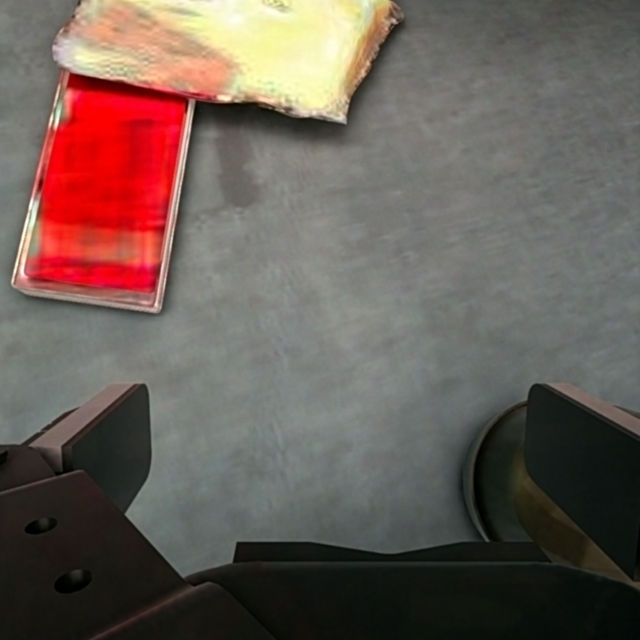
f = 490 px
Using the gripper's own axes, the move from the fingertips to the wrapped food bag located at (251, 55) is 3.4 centimeters to the left, 14.0 centimeters up and 16.2 centimeters forward.
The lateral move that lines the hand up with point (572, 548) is 8.8 centimeters to the right.
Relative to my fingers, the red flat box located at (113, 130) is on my left.
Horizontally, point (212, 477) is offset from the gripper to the left.
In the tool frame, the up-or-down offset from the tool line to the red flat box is 10.2 centimeters up.
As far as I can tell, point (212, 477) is 23.7 centimeters from the camera.
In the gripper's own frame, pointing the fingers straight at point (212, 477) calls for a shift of 5.1 centimeters to the left and 7.2 centimeters down.
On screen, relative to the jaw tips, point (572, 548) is lower.
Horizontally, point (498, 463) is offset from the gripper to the right.
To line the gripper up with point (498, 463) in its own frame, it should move 7.6 centimeters to the right and 5.2 centimeters down.
